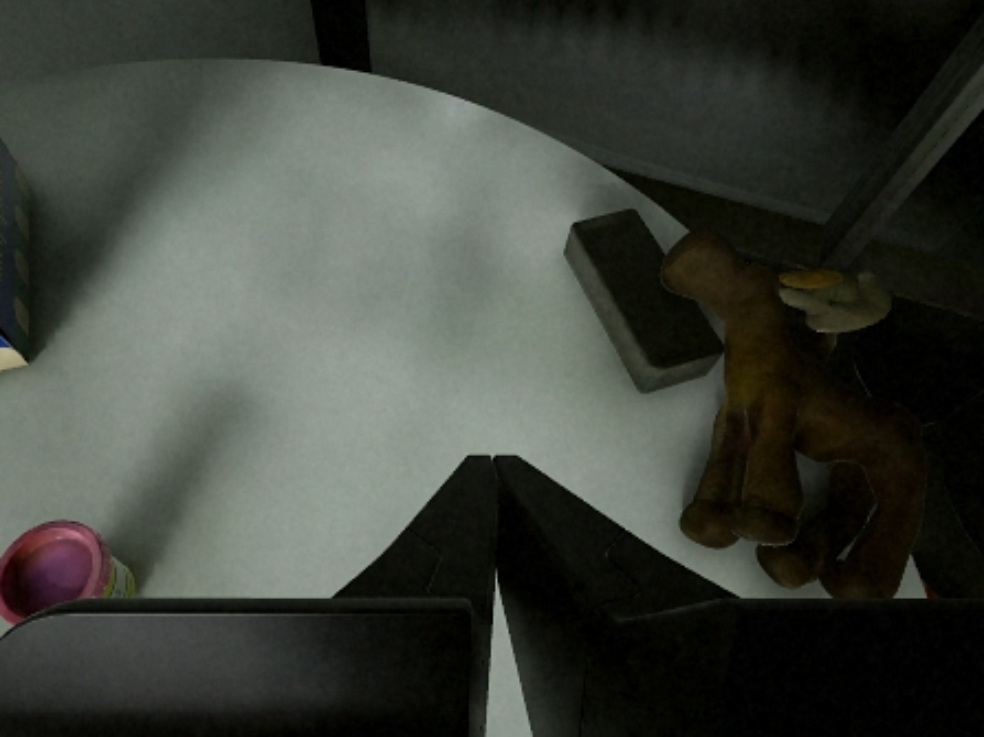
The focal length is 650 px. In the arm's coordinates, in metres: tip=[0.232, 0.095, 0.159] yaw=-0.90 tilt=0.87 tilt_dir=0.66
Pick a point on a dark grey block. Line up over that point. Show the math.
Dark grey block: at (613, 269)
Where the gripper would land: (448, 658)
Offset right in the image ~ 0.108 m
Offset up in the image ~ 0.231 m
Image right, in the arm's axes = (cos(yaw), sin(yaw)) = (cos(-0.90), sin(-0.90)) = (0.622, -0.783)
Image up, in the arm's axes = (-sin(yaw), cos(yaw)) = (0.783, 0.622)
Move = offset right * image right + offset up * image up = 0.108 * (0.622, -0.783) + 0.231 * (0.783, 0.622) = (0.248, 0.059) m
Goal = tip + move = (0.232, 0.095) + (0.248, 0.059) = (0.480, 0.154) m
Length of the move = sqrt(0.248**2 + 0.059**2) = 0.255 m
Already lined up (within 0.02 m)? 0.255 >= 0.02, so no
